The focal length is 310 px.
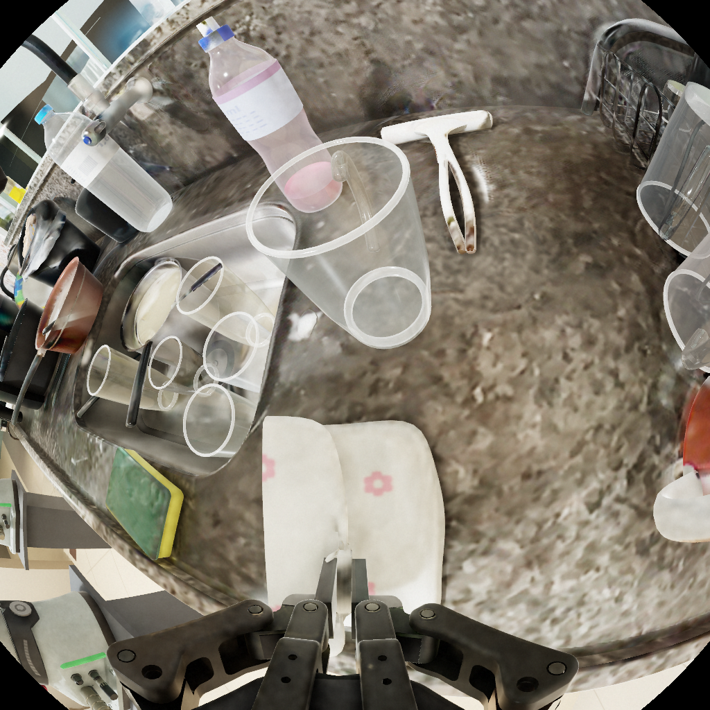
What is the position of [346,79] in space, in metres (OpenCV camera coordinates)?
(-0.011, -0.345, 0.287)

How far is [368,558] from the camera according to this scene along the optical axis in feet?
0.557

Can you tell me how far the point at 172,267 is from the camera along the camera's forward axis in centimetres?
47.6

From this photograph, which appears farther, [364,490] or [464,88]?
[464,88]

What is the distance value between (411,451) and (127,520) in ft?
0.945

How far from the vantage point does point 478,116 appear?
257mm

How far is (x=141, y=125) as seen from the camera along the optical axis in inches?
12.94

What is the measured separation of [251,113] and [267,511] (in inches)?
11.10

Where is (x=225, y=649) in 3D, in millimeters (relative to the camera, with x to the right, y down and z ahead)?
(-45, 101, 67)

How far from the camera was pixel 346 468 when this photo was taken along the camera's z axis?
0.198 metres

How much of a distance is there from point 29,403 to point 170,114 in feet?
2.136

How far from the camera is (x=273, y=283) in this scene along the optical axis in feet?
1.602

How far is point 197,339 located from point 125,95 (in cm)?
40.7

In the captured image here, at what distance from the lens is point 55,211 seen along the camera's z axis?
0.419 meters

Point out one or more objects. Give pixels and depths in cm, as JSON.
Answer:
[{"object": "green sponge", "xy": [157, 500], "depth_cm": 22.2}, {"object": "pink bottle", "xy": [258, 107], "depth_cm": 18.5}, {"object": "faucet", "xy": [136, 91], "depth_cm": 25.2}, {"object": "clear glass mug", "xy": [350, 222], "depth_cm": 20.0}, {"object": "clear water bottle", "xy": [131, 186], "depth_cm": 36.6}]

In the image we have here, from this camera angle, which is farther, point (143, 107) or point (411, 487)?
point (143, 107)

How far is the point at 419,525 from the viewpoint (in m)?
0.168
